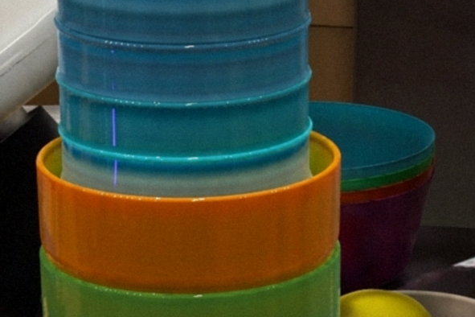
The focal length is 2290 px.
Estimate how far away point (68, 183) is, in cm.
63.3
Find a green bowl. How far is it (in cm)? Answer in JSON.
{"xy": [366, 182], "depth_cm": 103.6}
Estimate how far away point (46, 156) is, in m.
0.664
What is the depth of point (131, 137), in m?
0.627
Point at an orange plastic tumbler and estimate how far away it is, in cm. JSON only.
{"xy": [231, 253], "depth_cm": 62.5}
